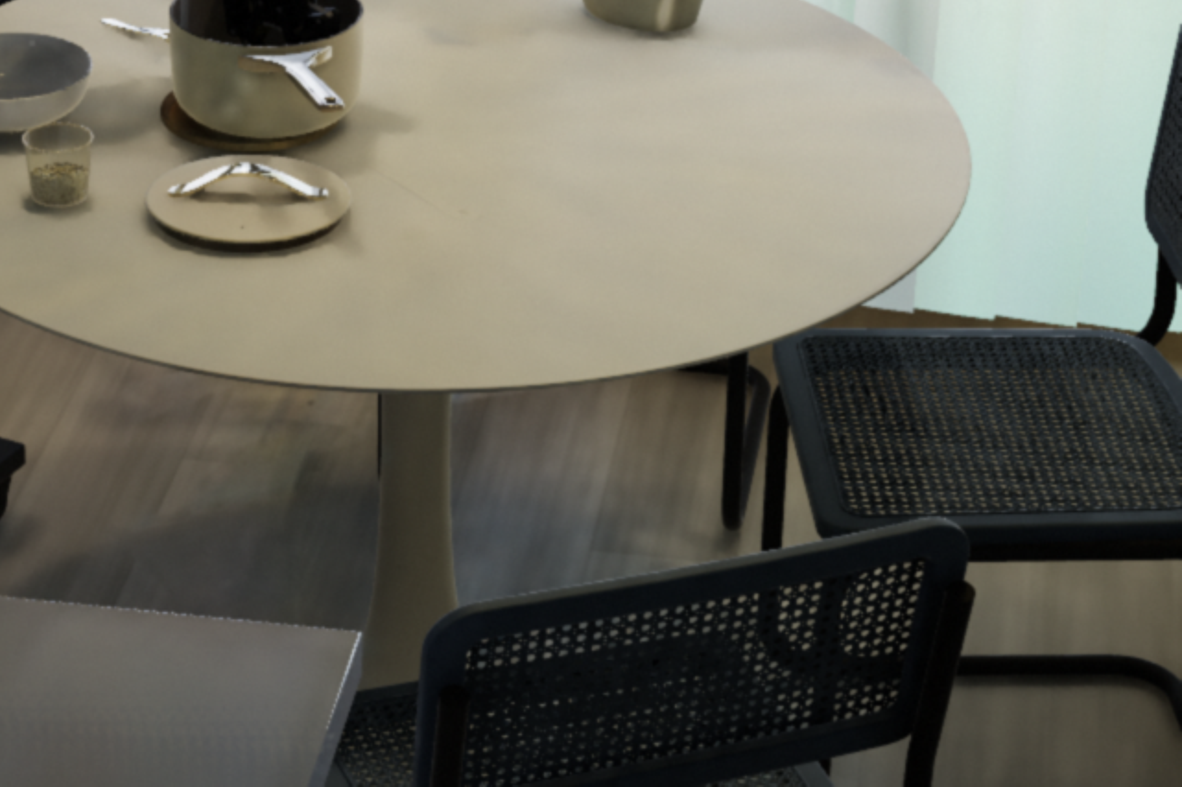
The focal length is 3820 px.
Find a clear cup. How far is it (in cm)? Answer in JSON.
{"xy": [69, 161], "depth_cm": 373.9}
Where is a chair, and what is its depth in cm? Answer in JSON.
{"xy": [935, 603], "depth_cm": 309.1}
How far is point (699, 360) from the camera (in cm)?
349.3
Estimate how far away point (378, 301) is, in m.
3.59
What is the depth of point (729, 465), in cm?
463.1
